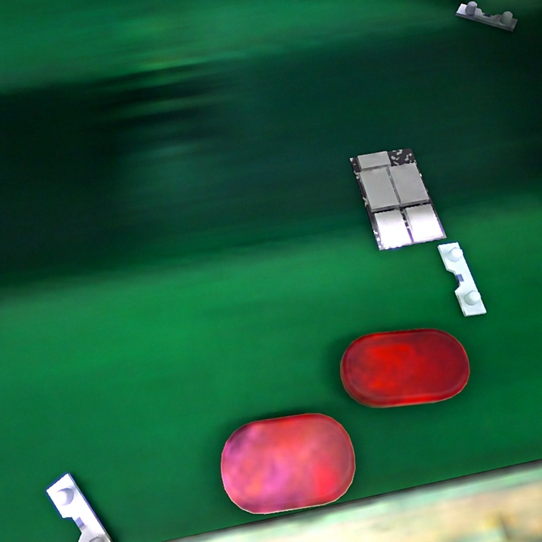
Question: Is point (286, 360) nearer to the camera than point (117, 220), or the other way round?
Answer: Point (286, 360).

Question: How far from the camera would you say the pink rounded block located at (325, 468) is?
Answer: Roughly 0.184 meters.

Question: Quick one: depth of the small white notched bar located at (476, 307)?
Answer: Roughly 0.222 meters.

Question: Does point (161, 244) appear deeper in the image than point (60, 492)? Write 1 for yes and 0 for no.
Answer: 1

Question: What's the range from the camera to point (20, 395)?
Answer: Roughly 0.212 meters.

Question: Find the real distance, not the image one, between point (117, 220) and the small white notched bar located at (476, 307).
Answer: Roughly 0.202 meters.

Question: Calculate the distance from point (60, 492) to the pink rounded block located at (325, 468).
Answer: Roughly 0.115 meters.

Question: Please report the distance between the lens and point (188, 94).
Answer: Roughly 0.288 meters.

